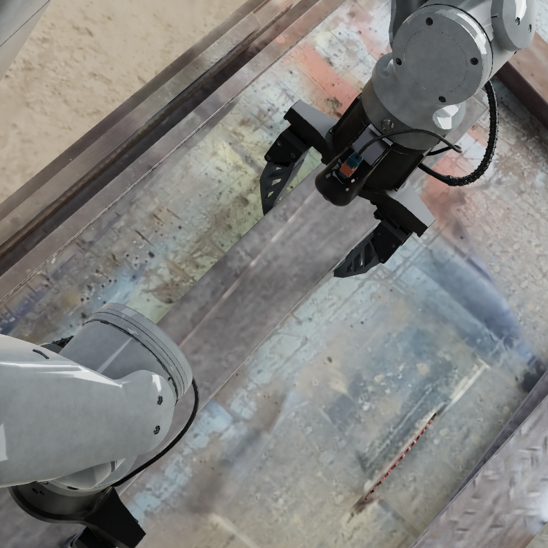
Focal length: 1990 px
<question>What distance separates the surface at x=335, y=229 from the surface at x=239, y=193?</question>
<answer>Approximately 0.3 feet.</answer>
<question>What distance separates the surface at x=428, y=497 from the grey plank at x=503, y=493?</question>
<answer>Approximately 0.2 feet.</answer>
<question>What distance separates the surface at x=511, y=185 from the surface at x=246, y=529?</question>
<answer>Approximately 1.6 feet.</answer>
<question>What distance separates the surface at x=297, y=232 from the surface at x=259, y=512?</question>
<answer>Approximately 0.8 feet.</answer>
<question>Let me know the depth of the grey plank at x=503, y=493.</question>
<answer>About 5.4 feet.</answer>
<question>please estimate depth for the surface at x=259, y=512</question>
<answer>Estimated at 5.3 feet.</answer>
